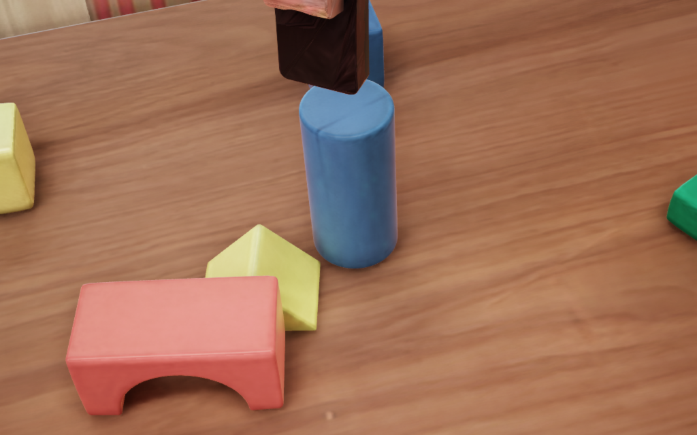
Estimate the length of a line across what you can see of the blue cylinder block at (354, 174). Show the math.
True size ≈ 2.9 cm
Edges: (306, 180), (396, 170)
Size in pixels = √((396 - 306)² + (180 - 170)²) = 91 px
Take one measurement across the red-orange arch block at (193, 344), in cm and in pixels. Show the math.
True size ≈ 6.2 cm
Edges: (67, 349), (285, 341)
Size in pixels = √((285 - 67)² + (349 - 341)²) = 218 px
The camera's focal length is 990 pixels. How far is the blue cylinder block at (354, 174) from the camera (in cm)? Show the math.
Depth = focal length · true size / size in pixels = 990 · 2.9 / 91 = 31.5 cm
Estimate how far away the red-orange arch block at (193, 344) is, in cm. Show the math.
Depth = focal length · true size / size in pixels = 990 · 6.2 / 218 = 28.2 cm
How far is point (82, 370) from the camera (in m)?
0.283
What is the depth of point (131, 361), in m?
0.281
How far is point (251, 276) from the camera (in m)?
0.299
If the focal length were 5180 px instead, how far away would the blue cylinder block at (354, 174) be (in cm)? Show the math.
Depth = focal length · true size / size in pixels = 5180 · 2.9 / 91 = 165.1 cm
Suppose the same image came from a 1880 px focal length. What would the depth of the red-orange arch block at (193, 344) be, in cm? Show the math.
Depth = focal length · true size / size in pixels = 1880 · 6.2 / 218 = 53.5 cm
